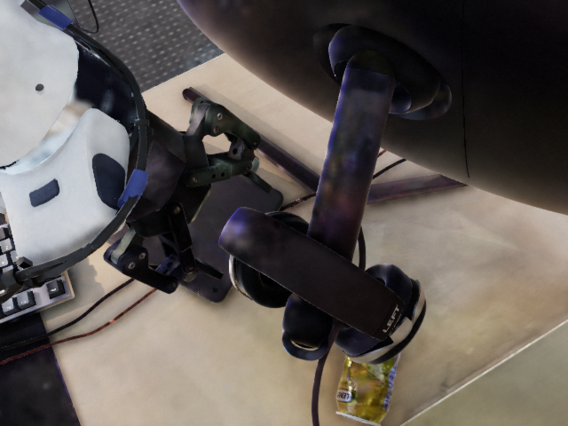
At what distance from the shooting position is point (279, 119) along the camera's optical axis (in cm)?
85.9

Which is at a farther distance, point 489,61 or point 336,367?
point 336,367

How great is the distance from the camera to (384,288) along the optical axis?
18.57 inches

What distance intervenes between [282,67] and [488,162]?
0.23 metres

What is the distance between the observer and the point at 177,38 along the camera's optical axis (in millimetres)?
1779

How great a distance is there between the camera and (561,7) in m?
0.34

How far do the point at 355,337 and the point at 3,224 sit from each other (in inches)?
20.86

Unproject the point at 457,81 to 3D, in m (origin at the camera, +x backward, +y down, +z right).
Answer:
(-0.451, -0.102, 0.134)

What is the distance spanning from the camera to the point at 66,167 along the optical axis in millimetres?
315

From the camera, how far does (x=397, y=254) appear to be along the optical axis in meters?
0.79

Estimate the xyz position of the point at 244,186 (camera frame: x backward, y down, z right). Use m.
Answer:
(-0.801, -0.036, -0.054)

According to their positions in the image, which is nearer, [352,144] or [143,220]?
[143,220]

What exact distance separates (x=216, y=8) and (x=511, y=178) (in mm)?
341

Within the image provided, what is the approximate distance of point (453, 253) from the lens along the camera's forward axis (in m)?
0.79

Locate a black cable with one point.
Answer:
(317, 392)

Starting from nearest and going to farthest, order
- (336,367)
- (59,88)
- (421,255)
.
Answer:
1. (59,88)
2. (336,367)
3. (421,255)

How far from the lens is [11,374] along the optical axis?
2.404 feet

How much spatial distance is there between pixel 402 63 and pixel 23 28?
0.922 feet
